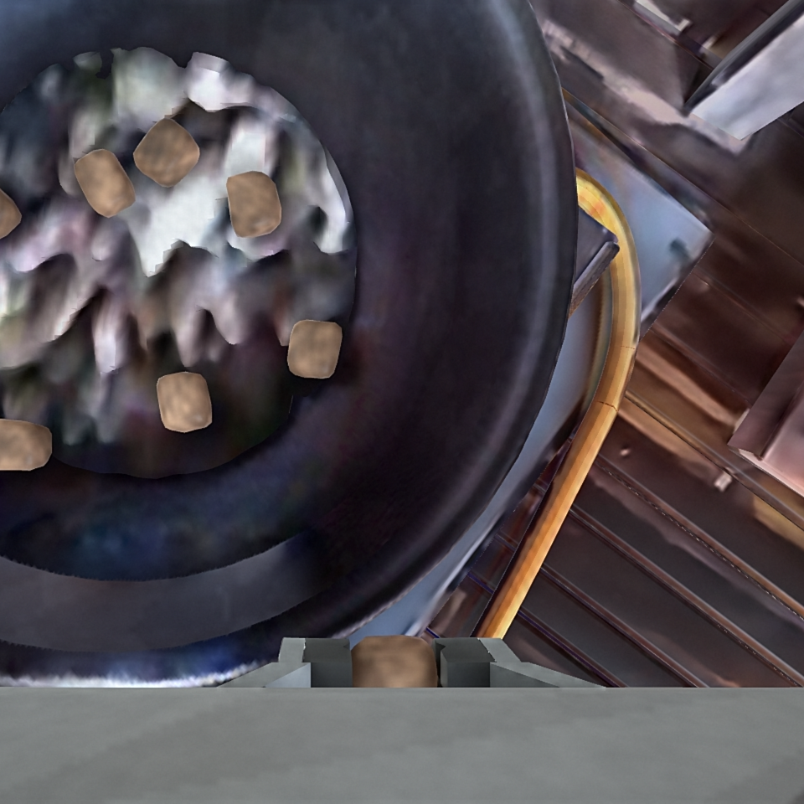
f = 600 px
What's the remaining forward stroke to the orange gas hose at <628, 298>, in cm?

21.0 cm

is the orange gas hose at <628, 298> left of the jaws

no

